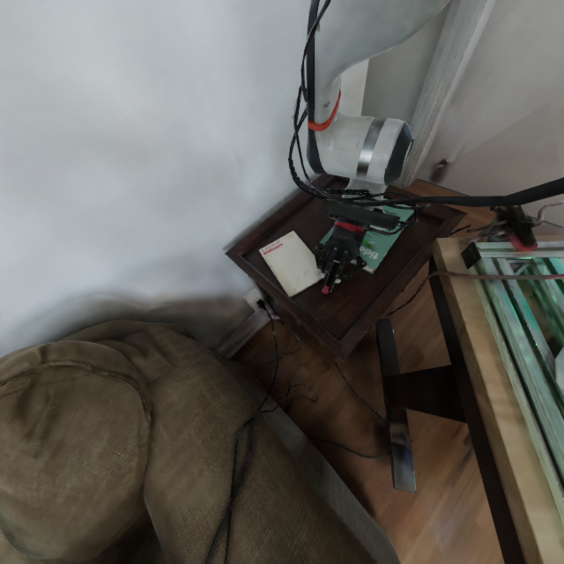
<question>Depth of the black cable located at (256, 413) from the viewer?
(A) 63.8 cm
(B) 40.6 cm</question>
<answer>B</answer>
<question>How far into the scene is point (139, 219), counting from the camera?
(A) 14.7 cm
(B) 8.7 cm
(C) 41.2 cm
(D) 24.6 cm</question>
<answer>C</answer>
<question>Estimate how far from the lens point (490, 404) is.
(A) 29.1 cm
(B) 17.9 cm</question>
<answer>A</answer>
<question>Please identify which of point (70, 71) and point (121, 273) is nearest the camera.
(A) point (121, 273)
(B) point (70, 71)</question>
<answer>B</answer>
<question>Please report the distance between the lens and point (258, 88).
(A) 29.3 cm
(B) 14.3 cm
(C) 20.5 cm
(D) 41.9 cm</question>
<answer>D</answer>
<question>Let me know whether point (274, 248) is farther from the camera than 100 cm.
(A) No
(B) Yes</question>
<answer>A</answer>
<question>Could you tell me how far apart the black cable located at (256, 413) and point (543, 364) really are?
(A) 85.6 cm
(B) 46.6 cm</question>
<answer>B</answer>
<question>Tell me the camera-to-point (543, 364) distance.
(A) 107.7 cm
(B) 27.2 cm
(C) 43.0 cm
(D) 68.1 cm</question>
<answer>B</answer>
